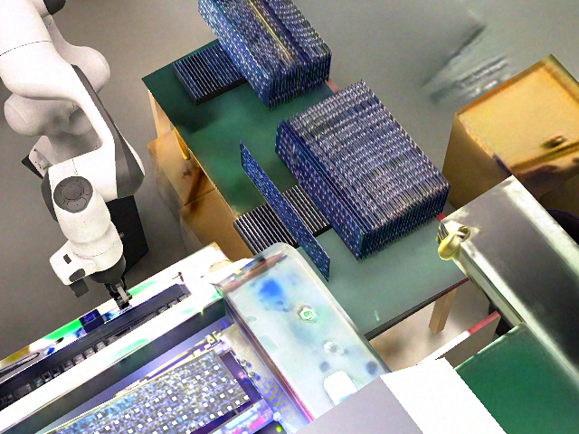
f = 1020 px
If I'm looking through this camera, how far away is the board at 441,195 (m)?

about 2.35 m

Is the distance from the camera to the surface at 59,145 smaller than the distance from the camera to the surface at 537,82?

yes

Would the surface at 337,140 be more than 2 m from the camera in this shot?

yes

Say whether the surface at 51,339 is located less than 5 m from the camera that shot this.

yes

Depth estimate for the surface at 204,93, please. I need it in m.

about 2.61 m

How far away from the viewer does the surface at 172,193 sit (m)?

about 2.82 m

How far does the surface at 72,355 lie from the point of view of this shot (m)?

about 2.03 m

